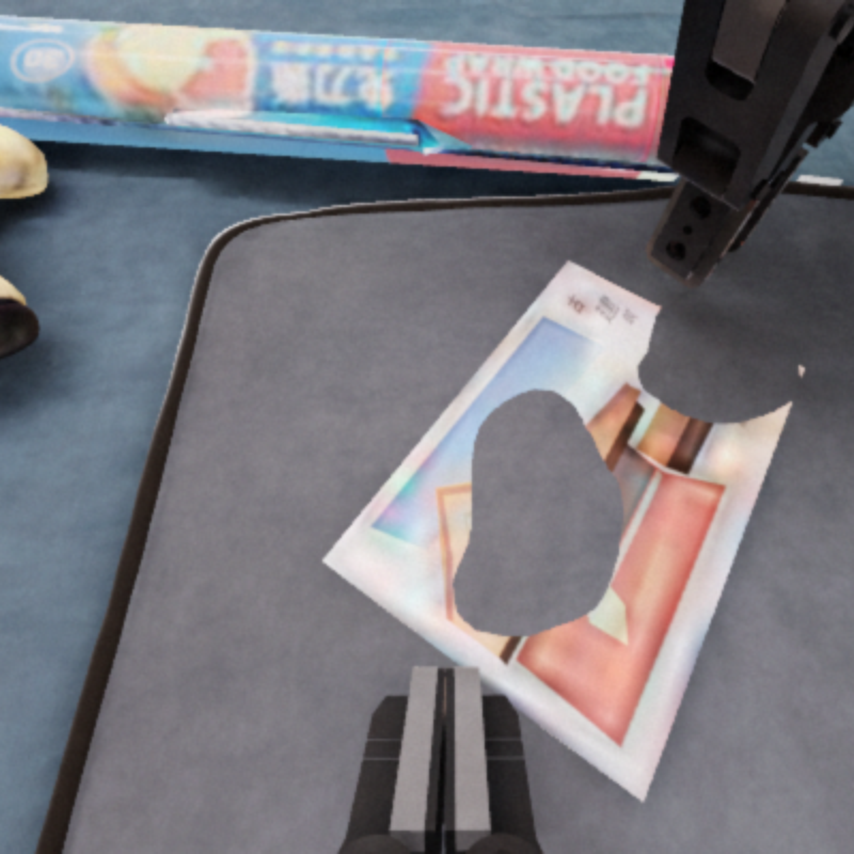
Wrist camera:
I need the offset from my fingertips to point <174, 509> along my own left/right, up/down and forward/back axes. A rough figure will do.
left: 8cm, then up: 2cm, then forward: 6cm
After going 7cm forward, am I still short of the picture card located at <679, 568>? Return a boolean.
false
aim check on the picture card located at <679, 568>, tolerance 4cm
Return a boolean.
false
How much should the hand move in the plane at right angles to the fingers to point right at the plastic food wrap roll located at <346, 84>? A rough figure will do.
left: 4cm, then up: 15cm
